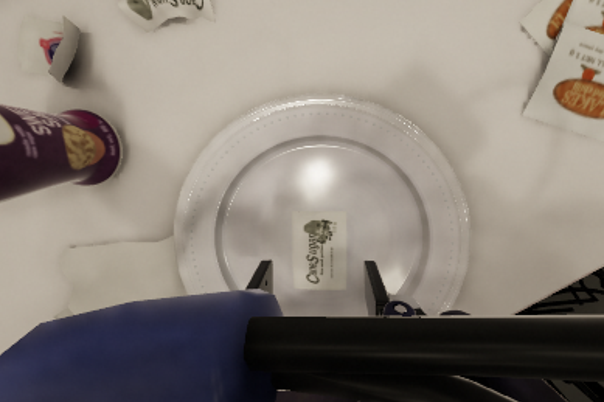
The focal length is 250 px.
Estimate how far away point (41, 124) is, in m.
0.120
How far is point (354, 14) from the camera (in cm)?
15.2
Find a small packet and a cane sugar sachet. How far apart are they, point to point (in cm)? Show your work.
Small packet: pixel (600, 101), depth: about 15.1 cm
Cane sugar sachet: pixel (328, 259), depth: about 16.7 cm
Difference in the image plane: about 19.4 cm
Depth difference = 16.7 - 15.1 = 1.6 cm
Distance = sqrt(difference in the image plane^2 + depth difference^2) = sqrt(19.4^2 + 1.6^2) = 19.5 cm
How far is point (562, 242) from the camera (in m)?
0.170
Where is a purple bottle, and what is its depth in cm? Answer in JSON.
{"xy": [44, 155], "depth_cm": 11.7}
